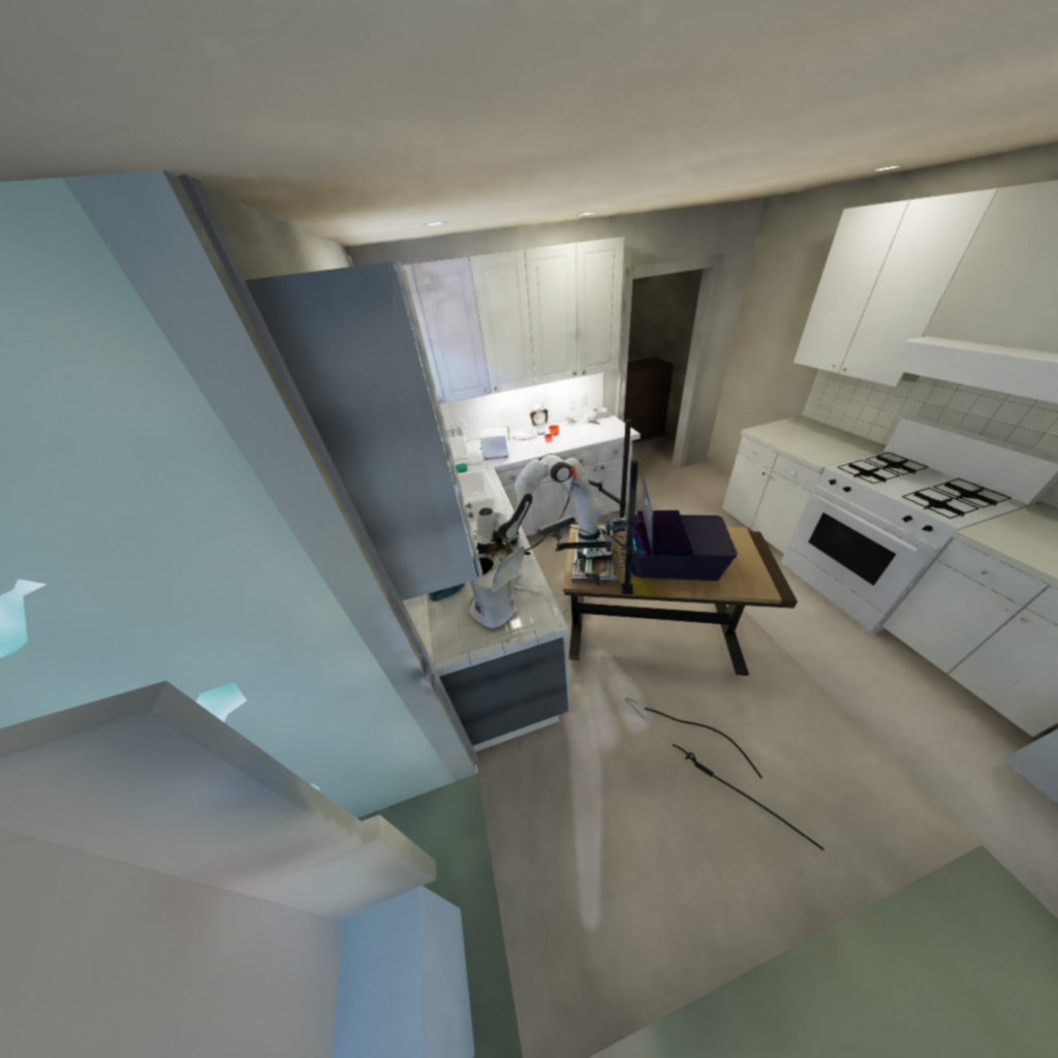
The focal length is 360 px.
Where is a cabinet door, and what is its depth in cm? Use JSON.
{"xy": [548, 351], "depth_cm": 288.7}
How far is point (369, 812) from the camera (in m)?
1.92
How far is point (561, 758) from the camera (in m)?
2.04
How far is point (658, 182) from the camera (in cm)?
130.2
